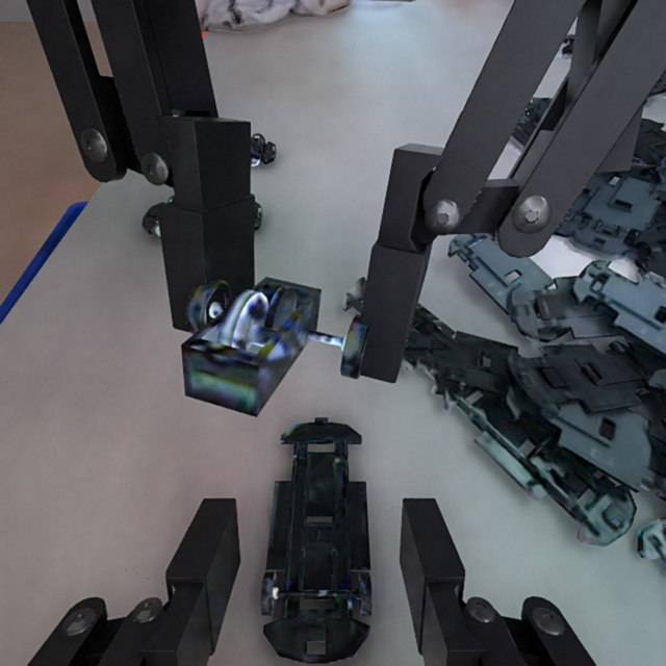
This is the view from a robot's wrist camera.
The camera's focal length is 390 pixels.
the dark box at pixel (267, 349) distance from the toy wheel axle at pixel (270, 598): 3.4 inches
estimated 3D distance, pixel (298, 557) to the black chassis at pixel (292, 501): 0.6 inches
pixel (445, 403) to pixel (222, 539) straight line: 3.5 inches
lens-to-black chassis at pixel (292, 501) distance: 4.7 inches
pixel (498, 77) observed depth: 1.6 inches
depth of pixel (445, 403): 5.5 inches
